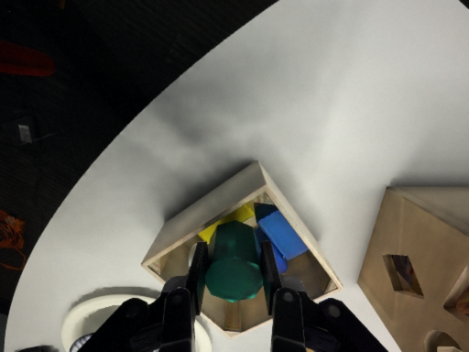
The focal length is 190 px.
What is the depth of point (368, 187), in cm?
20.6
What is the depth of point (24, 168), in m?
0.989
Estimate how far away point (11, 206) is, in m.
1.073
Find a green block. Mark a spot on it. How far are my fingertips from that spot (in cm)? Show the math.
Where the fingertips would meet: pixel (233, 249), depth ~ 13.8 cm
Green block: pixel (225, 265), depth ~ 12.0 cm
Ahead = object depth - fingertip depth = 12.0 - 13.8 = -1.8 cm
Right of the fingertips ~ -0.5 cm
Down from the fingertips ~ 0.3 cm
Distance = sqrt(ahead**2 + right**2 + down**2) = sqrt((-1.8)**2 + (-0.5)**2 + 0.3**2) = 1.9 cm
